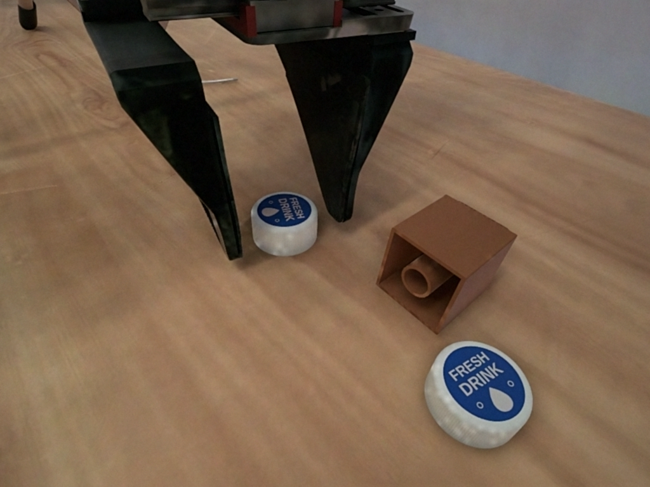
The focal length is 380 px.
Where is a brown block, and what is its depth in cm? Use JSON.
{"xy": [439, 283], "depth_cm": 13.9}
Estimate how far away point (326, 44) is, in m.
0.148
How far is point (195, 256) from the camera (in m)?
0.167
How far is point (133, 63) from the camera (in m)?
0.101
